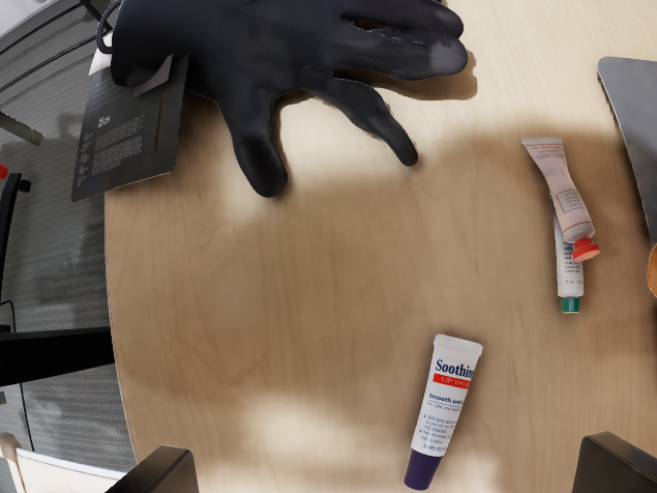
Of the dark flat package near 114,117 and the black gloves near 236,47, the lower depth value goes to the black gloves.
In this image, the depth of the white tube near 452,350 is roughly 18.3 centimeters.
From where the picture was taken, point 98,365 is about 69.4 centimeters away.
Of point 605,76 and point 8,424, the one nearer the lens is point 605,76.
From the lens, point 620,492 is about 4.5 centimeters away.
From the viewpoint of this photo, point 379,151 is 20.8 centimeters away.
